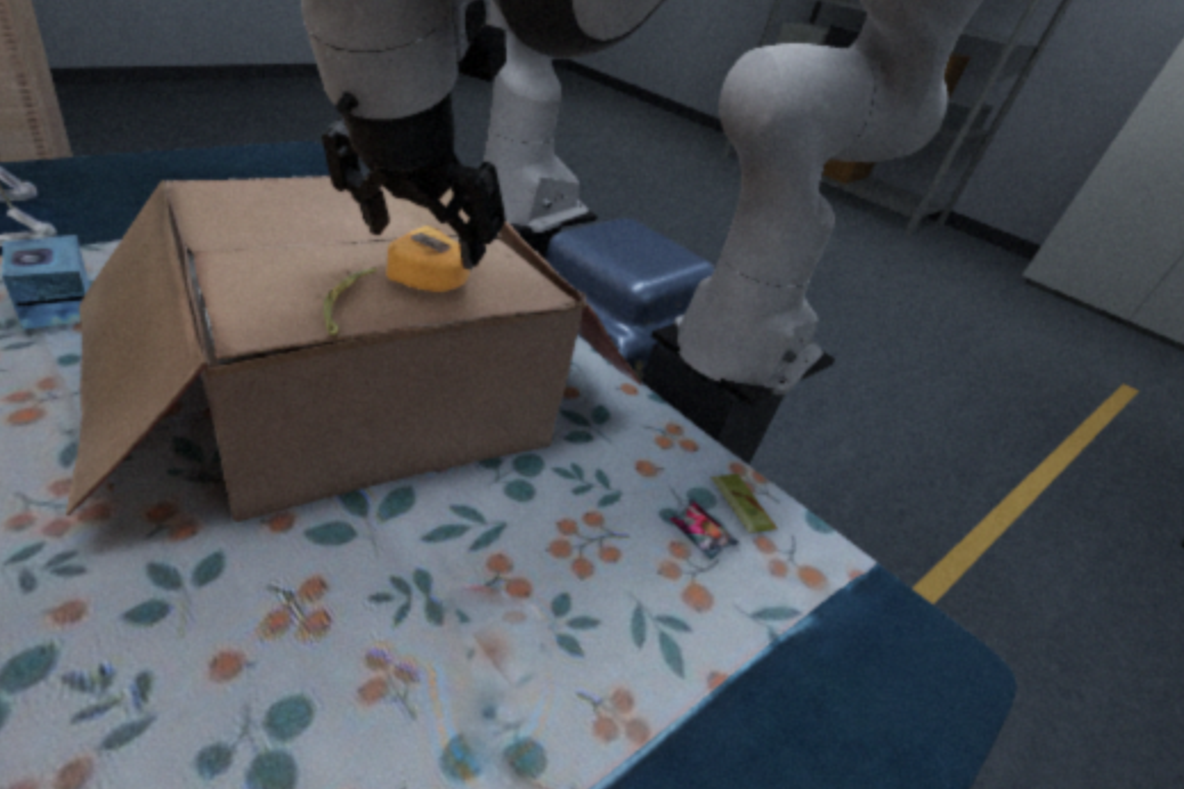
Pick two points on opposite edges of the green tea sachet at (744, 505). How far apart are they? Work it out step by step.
Actual span ≈ 7.4 cm
Opposite edges: (723, 474), (763, 531)
Span in the image = sqrt((763 - 723)^2 + (531 - 474)^2) = 70 px
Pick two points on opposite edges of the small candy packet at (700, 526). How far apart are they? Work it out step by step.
Actual span ≈ 5.4 cm
Opposite edges: (682, 508), (722, 549)
Span in the image = sqrt((722 - 682)^2 + (549 - 508)^2) = 57 px
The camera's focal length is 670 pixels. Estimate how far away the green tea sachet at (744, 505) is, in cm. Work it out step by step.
Distance = focal length * actual span / span in the image = 670 * 7.4 / 70 = 70.8 cm
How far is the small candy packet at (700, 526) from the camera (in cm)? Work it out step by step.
Distance = focal length * actual span / span in the image = 670 * 5.4 / 57 = 63.5 cm
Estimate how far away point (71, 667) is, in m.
0.461
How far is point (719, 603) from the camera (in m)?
0.587
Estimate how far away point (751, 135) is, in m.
0.680
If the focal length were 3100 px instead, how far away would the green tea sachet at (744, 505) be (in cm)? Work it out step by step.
Distance = focal length * actual span / span in the image = 3100 * 7.4 / 70 = 327.7 cm
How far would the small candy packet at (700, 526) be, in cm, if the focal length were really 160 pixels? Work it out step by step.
Distance = focal length * actual span / span in the image = 160 * 5.4 / 57 = 15.2 cm
